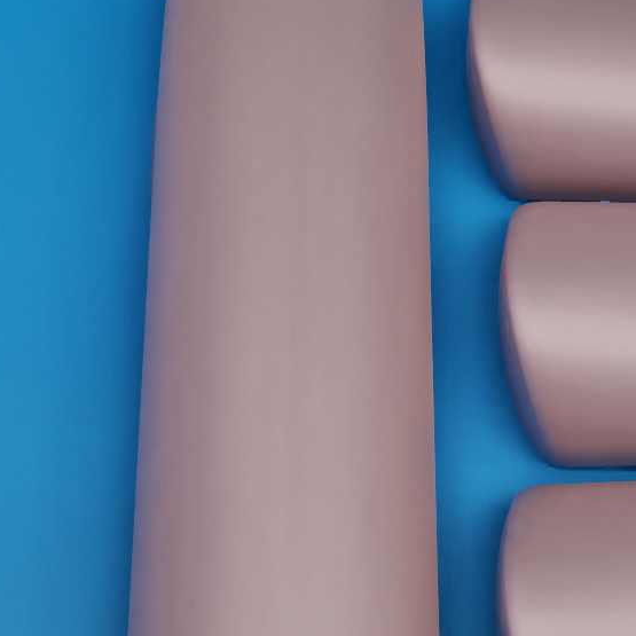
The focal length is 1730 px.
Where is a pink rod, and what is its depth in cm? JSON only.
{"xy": [326, 142], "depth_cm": 16.0}
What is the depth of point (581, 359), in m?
0.17
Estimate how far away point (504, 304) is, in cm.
17.1
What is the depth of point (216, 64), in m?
0.16
